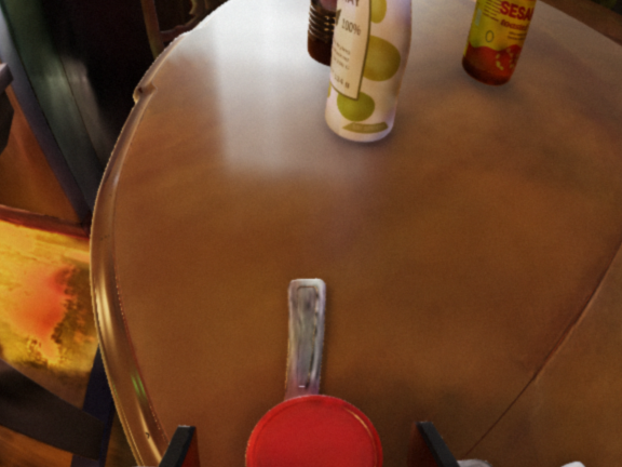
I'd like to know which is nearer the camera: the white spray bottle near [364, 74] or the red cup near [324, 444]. the red cup
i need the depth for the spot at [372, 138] 282 millimeters
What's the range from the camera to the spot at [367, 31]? 218 millimeters
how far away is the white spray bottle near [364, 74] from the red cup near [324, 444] 209 millimeters
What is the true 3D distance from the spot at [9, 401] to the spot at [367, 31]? 593 millimeters
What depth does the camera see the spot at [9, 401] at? 404 millimeters
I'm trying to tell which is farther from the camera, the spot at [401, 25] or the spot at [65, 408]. the spot at [65, 408]
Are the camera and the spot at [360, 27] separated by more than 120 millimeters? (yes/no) yes
